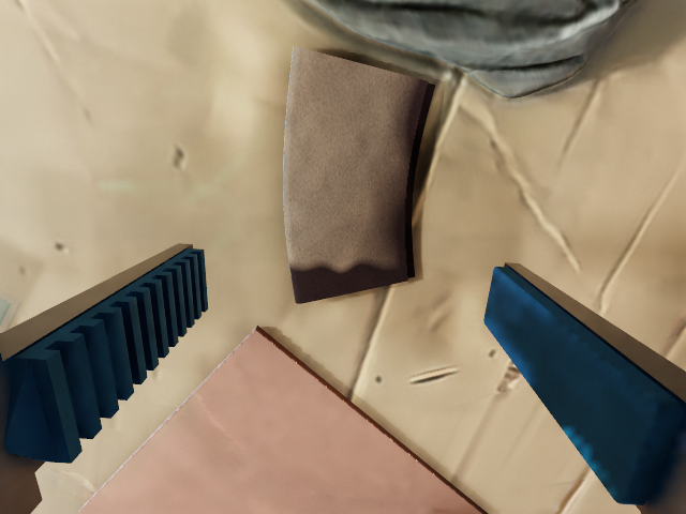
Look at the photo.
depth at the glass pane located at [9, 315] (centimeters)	14.2
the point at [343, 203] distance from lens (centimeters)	12.4
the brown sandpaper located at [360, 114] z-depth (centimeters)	11.5
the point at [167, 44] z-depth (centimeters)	11.5
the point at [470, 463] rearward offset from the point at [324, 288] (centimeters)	3.2
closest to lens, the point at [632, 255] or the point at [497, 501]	point at [632, 255]
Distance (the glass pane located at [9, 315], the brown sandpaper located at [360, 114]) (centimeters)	16.0
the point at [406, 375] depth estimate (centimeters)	15.3
